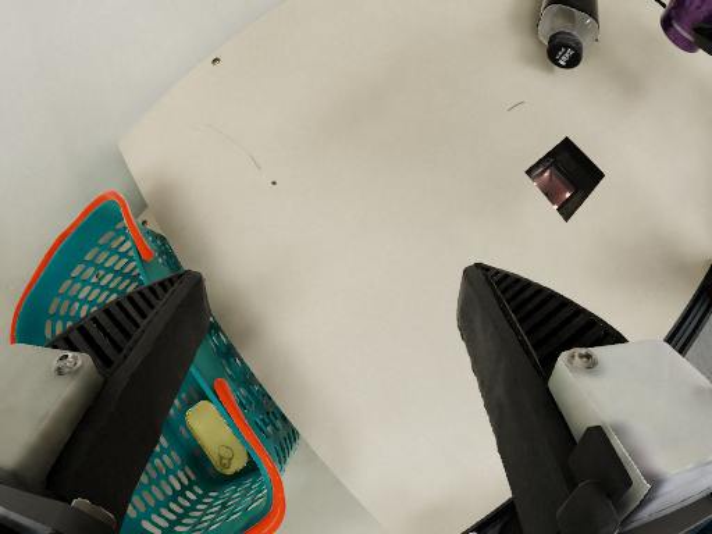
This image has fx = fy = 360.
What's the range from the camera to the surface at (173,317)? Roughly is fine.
9 cm
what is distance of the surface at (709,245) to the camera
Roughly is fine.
27 cm
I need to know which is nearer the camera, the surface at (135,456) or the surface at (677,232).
the surface at (135,456)
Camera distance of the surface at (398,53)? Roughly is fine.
35 cm
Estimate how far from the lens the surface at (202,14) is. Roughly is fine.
33 cm
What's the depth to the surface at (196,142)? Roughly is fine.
37 cm
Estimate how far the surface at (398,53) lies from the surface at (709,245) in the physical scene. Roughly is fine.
42 cm
